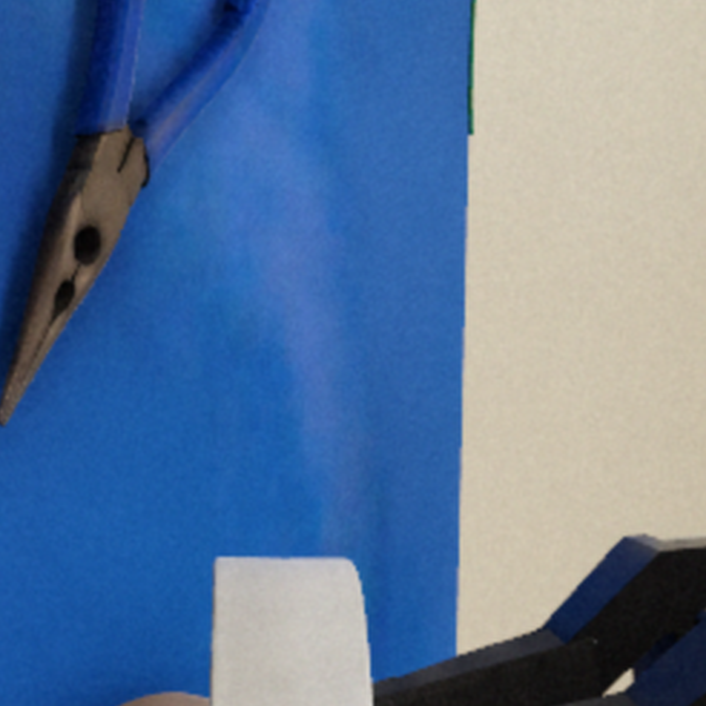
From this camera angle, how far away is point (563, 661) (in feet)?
0.76

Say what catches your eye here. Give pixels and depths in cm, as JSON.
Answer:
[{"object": "blue-handled needle-nose pliers", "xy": [93, 233], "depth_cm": 34.6}]

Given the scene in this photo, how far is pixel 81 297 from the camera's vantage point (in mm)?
341

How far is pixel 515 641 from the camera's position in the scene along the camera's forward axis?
244 millimetres

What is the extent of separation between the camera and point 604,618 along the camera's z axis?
23.4cm

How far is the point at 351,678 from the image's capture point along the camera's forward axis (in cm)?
16.3
